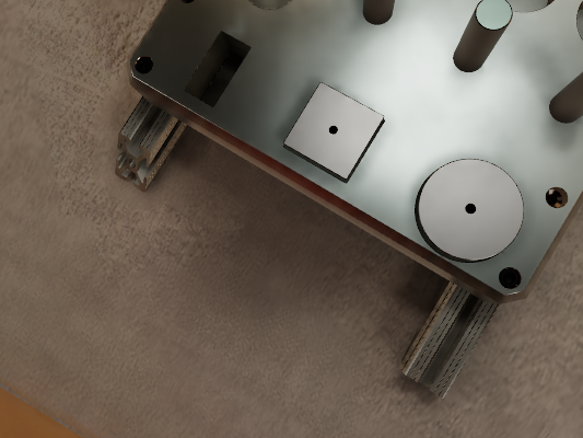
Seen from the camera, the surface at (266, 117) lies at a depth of 27.1 cm.
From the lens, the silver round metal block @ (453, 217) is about 25.0 cm away.
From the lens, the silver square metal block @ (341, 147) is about 25.8 cm away.
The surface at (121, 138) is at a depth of 32.1 cm.
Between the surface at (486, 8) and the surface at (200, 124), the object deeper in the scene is the surface at (200, 124).
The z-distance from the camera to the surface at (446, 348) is 29.2 cm.
